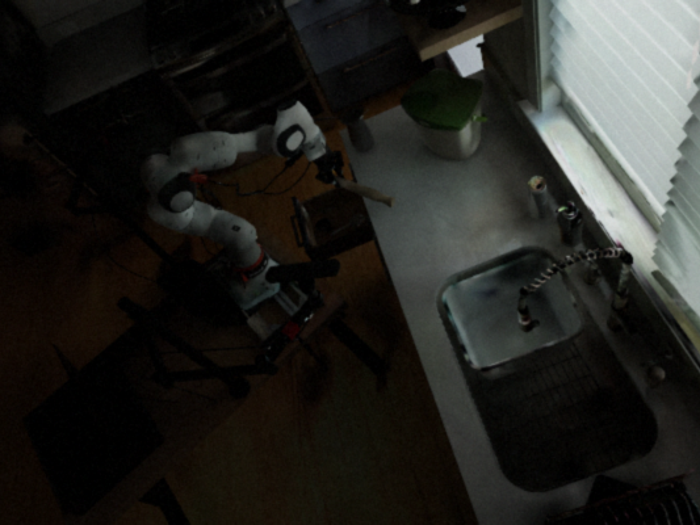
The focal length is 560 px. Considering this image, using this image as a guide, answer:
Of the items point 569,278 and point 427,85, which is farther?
point 427,85

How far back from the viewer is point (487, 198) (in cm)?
188.9

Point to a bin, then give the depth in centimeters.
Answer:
(448, 103), 186.2 centimeters

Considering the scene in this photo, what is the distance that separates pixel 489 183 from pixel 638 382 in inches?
31.59

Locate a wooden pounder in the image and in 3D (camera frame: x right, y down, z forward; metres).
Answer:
(378, 196), at (0.100, -0.229, 1.938)

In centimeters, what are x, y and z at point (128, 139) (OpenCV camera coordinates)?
(-133.1, -73.8, 341.4)

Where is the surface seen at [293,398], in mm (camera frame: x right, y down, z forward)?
(-274, 663, 2755)

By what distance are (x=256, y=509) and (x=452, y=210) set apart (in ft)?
5.306

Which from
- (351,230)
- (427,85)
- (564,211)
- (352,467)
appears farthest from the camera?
(352,467)

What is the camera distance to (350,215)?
8.012 ft

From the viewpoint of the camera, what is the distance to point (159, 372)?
136.5 cm

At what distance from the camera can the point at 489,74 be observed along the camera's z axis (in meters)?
2.162

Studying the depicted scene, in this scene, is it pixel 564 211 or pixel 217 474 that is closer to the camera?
pixel 564 211

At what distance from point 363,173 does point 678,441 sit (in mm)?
1326

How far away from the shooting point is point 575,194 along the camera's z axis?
1.704 meters

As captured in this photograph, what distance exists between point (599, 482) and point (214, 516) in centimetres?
183.7

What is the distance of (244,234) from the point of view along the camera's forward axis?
1827 mm

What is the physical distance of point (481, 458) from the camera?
4.827ft

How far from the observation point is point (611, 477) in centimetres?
135.4
